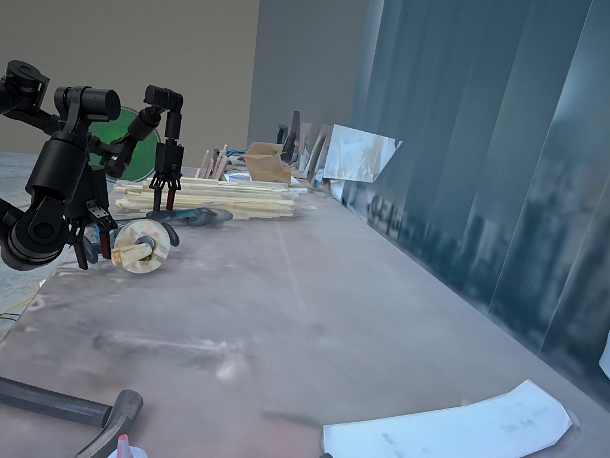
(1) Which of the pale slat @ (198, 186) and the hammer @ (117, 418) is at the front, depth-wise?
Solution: hammer
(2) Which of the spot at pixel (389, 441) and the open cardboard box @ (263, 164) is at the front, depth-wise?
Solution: spot at pixel (389, 441)
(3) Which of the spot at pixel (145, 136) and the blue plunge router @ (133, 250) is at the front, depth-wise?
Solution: blue plunge router @ (133, 250)
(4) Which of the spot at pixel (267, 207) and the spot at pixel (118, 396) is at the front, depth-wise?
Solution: spot at pixel (118, 396)
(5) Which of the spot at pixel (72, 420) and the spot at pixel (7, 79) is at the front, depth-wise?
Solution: spot at pixel (72, 420)
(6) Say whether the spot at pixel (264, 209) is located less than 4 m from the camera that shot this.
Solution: Yep
